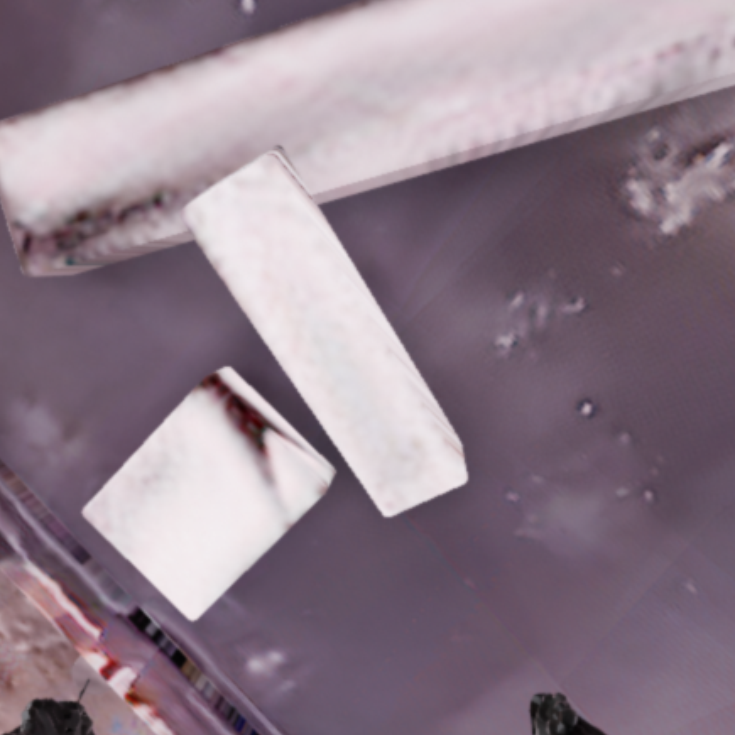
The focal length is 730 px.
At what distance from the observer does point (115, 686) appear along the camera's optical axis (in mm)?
272

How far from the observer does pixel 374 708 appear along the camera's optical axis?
0.268 meters

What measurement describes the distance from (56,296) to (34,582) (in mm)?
108

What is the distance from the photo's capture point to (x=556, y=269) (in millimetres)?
239

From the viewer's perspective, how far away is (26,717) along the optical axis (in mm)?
72

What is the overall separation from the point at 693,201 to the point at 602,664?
159 millimetres

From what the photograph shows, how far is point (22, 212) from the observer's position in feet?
0.729

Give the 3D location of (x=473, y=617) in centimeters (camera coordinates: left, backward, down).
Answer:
(-3.7, -25.9, 8.9)

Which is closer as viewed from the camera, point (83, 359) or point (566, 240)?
point (566, 240)

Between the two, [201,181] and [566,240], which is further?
[566,240]

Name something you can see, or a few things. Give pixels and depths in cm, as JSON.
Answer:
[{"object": "wooden offcut", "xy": [384, 440], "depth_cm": 21.9}]

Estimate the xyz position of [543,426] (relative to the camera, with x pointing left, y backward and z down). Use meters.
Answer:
(-0.059, -0.247, 0.020)

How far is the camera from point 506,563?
25.5 centimetres

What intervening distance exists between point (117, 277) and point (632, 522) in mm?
197

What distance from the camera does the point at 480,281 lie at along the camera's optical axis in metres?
0.242

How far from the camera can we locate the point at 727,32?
7.71 inches

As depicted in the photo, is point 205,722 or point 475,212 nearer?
point 475,212

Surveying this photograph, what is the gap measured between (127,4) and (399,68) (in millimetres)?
104
